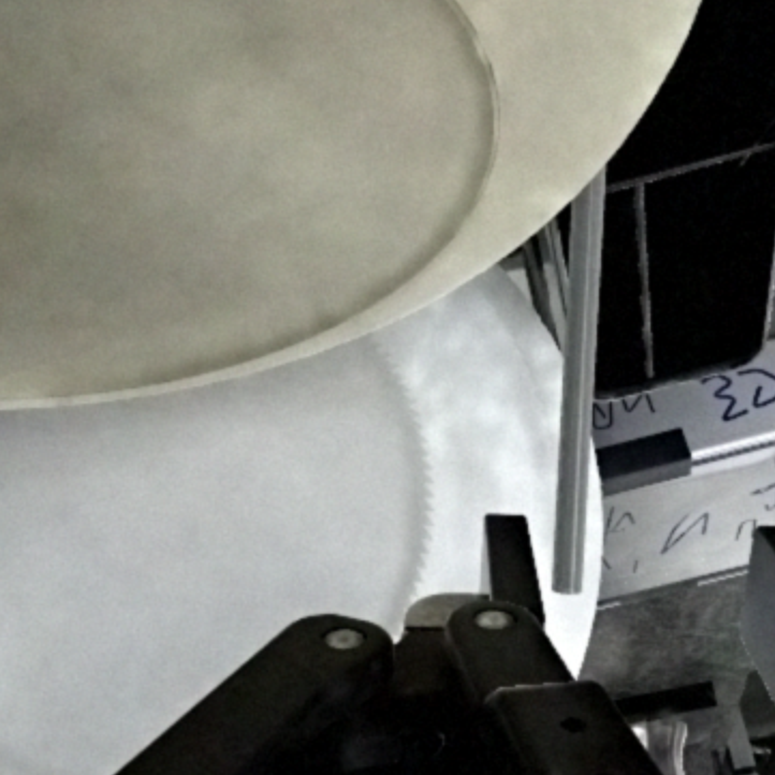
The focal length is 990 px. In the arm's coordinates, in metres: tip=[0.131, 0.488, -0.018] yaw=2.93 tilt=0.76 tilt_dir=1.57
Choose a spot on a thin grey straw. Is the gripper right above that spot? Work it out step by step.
Thin grey straw: pixel (574, 408)
Going straight down, the gripper lands at: (545, 222)
Offset right in the image ≈ 0.008 m
Offset up in the image ≈ -0.047 m
Image right, in the arm's axes = (cos(yaw), sin(yaw)) = (cos(2.93), sin(2.93)) = (-0.978, 0.210)
Image up, in the arm's axes = (-sin(yaw), cos(yaw)) = (-0.210, -0.978)
Move = offset right × image right + offset up × image up = 0.008 × (-0.978, 0.210) + (-0.047) × (-0.210, -0.978) = (0.002, 0.048) m
Goal = tip + move = (0.131, 0.488) + (0.002, 0.048) = (0.133, 0.536) m
Length of the move = √(0.002² + 0.048²) = 0.048 m
Lined up (within 0.02 m)? 0.048 ≥ 0.02, so no
